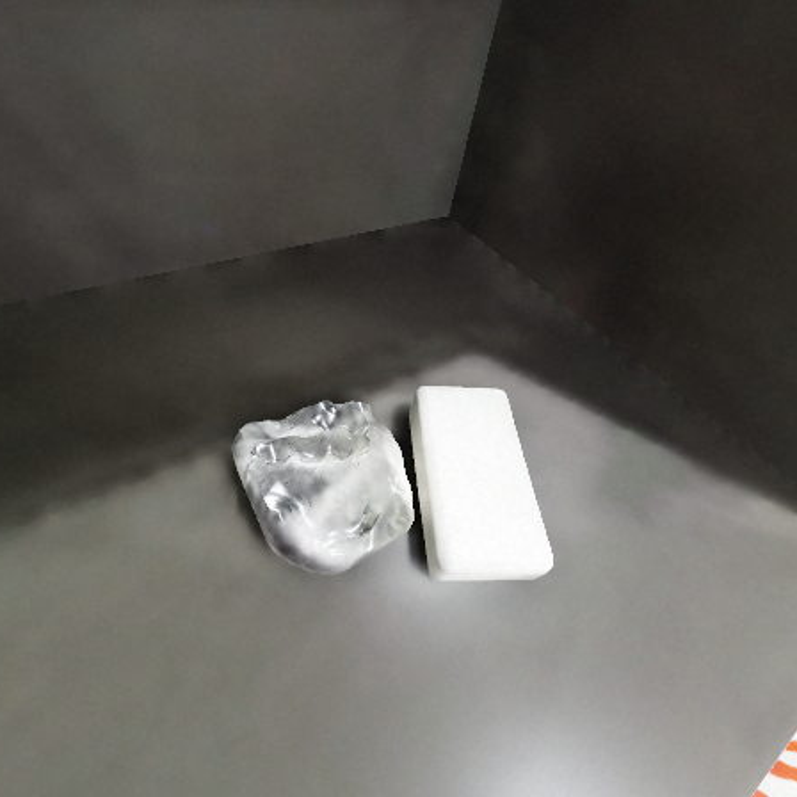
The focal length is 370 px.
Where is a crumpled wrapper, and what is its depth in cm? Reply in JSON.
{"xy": [344, 484], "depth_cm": 7.6}
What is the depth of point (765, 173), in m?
0.091
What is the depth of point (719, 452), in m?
0.111
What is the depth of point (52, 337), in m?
0.115
